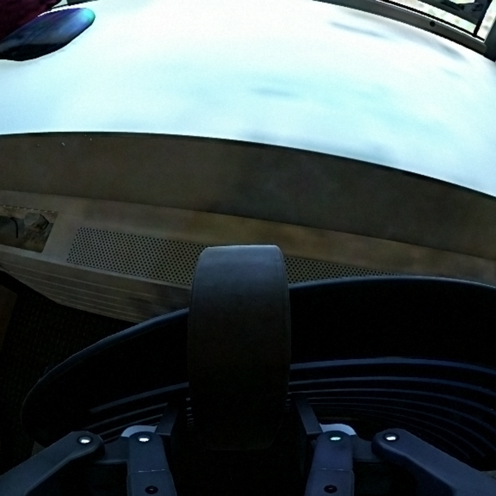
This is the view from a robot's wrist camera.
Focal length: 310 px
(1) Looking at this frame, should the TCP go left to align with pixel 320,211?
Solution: no
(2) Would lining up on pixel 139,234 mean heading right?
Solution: no
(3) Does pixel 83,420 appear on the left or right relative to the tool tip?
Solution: Left, that's it.
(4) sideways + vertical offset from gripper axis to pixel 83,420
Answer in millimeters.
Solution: Shift 87 millimeters to the left and 20 millimeters down.
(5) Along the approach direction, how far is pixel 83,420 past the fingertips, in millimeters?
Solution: Around 9 millimeters to go.
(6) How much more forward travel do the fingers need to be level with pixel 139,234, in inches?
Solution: 12.0 inches ahead.
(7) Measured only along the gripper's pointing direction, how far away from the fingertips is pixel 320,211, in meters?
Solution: Around 0.270 meters to go.
